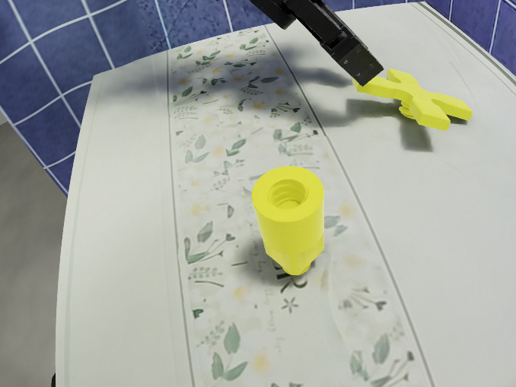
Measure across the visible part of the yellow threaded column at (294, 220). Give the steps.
Physical span ≈ 4.0 cm
Opposite edges: (257, 220), (324, 220)
Span in the image = 324 - 257 = 67 px
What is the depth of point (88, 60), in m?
0.49
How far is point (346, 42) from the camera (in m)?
0.26
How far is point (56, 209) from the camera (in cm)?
142.2
